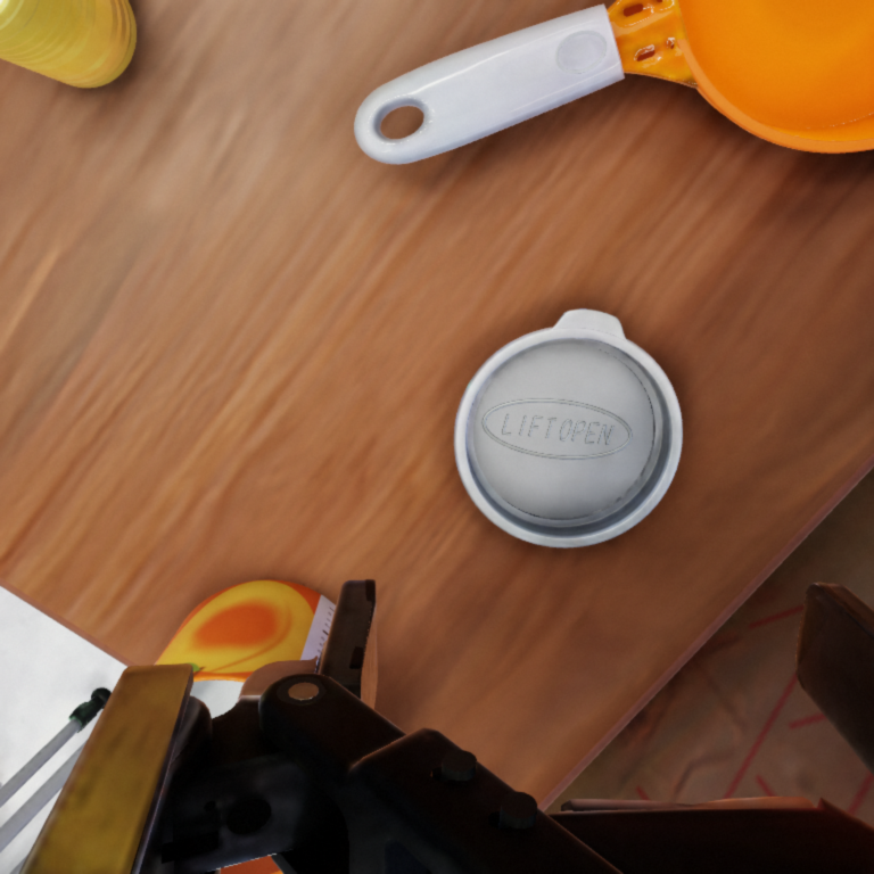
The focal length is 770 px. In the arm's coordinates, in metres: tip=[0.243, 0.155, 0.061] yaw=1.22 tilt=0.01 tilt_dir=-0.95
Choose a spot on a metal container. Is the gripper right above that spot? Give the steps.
Metal container: at (572, 427)
Spot straight below the gripper: (540, 488)
Gap right in the image ≈ 0.009 m
Gap up in the image ≈ 0.019 m
Image right, in the arm's axes = (cos(yaw), sin(yaw)) = (cos(1.22), sin(1.22)) = (0.344, 0.939)
Image up, in the arm's axes = (-sin(yaw), cos(yaw)) = (-0.939, 0.344)
Move = gap right × image right + gap up × image up = 0.009 × (0.344, 0.939) + 0.019 × (-0.939, 0.344) = (-0.015, 0.015) m
New position = tip + move = (0.243, 0.155) + (-0.015, 0.015) = (0.228, 0.170) m
Length of the move = √((-0.015)² + 0.015²) = 0.021 m
Lined up (within 0.02 m)? 0.021 ≥ 0.02, so no
